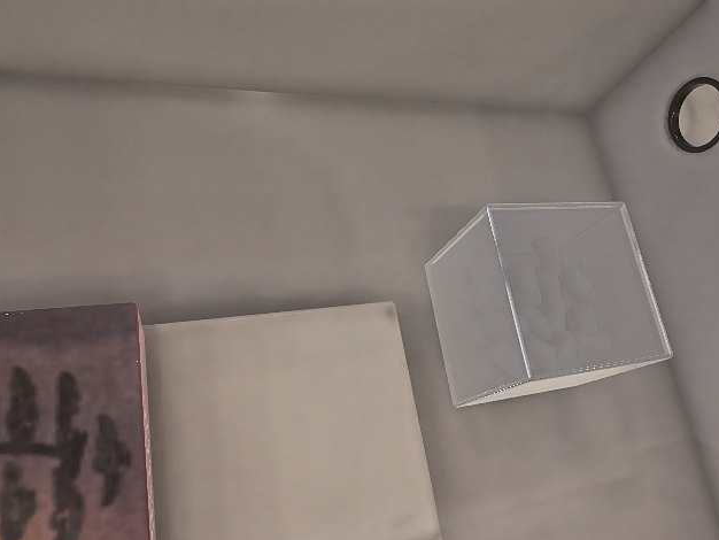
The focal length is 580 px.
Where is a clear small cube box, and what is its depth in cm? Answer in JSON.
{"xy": [587, 307], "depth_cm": 14.0}
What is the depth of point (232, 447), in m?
0.115
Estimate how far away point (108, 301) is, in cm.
13.9
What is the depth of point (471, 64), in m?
0.182
